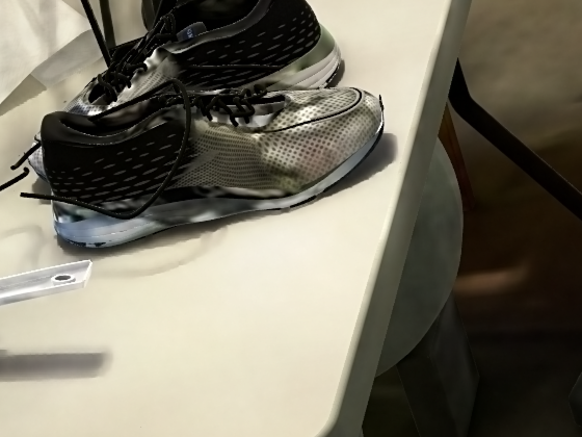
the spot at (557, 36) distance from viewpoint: 362 centimetres
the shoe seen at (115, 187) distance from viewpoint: 191 centimetres
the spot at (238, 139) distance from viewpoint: 189 centimetres
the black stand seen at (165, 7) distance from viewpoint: 209 centimetres
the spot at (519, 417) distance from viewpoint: 294 centimetres
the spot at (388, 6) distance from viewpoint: 212 centimetres
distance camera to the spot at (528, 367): 301 centimetres
